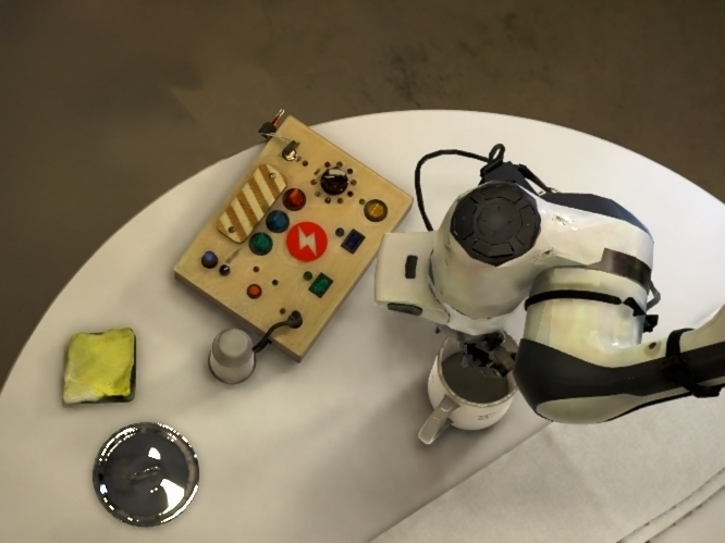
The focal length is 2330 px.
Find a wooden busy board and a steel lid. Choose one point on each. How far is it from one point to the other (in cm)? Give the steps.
Wooden busy board: pixel (338, 212), depth ≈ 224.9 cm
Steel lid: pixel (138, 473), depth ≈ 217.2 cm
Difference across the image ≈ 30.6 cm
Depth difference = 224.9 − 217.2 = 7.7 cm
Total distance = √(difference across the image² + depth difference²) = √(30.6² + 7.7²) = 31.6 cm
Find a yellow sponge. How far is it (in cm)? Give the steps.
Pixel: (109, 379)
Edges: (65, 365), (135, 365)
Size in pixels = 135 − 65 = 70 px
Actual size ≈ 6.7 cm
Distance from the camera = focal length × actual size ÷ size in pixels = 2330 × 6.7 ÷ 70 = 223.0 cm
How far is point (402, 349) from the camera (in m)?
2.243
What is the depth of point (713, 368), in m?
1.777
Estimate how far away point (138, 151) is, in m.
3.060
